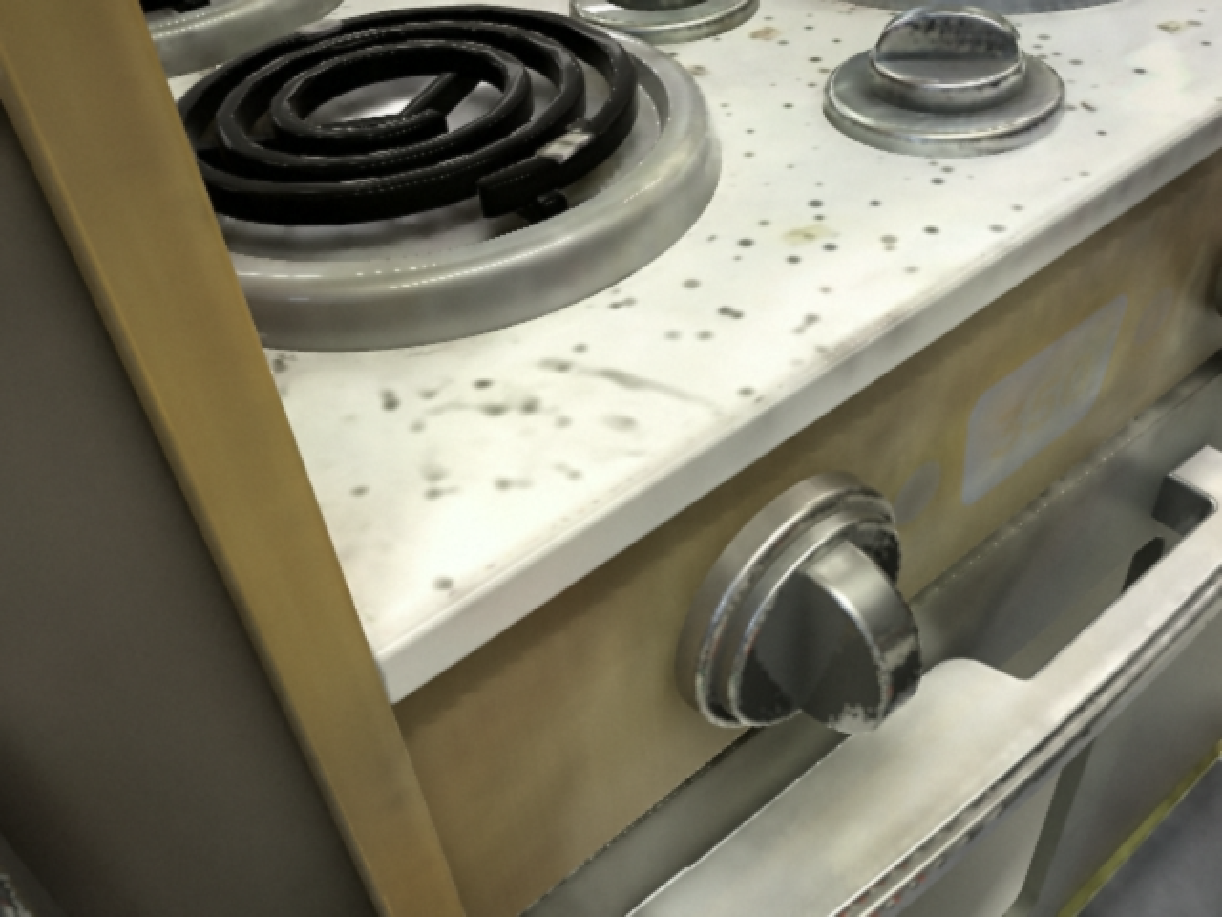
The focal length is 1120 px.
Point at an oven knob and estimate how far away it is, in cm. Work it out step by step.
Position in the image: (814, 650)
Edge pixels: (735, 620), (914, 620)
Size in the image = 914 - 735 = 179 px
Real size ≈ 3.1 cm
Depth = focal length * real size / size in the image = 1120 * 3.1 / 179 = 19.4 cm
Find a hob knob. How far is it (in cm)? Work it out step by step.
Position in the image: (957, 44)
Edge pixels: (869, 59), (1025, 59)
Size in the image = 1025 - 869 = 156 px
Real size ≈ 3.3 cm
Depth = focal length * real size / size in the image = 1120 * 3.3 / 156 = 23.7 cm
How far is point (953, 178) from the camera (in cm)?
23.0
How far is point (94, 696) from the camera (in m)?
0.130
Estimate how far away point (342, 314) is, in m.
0.198
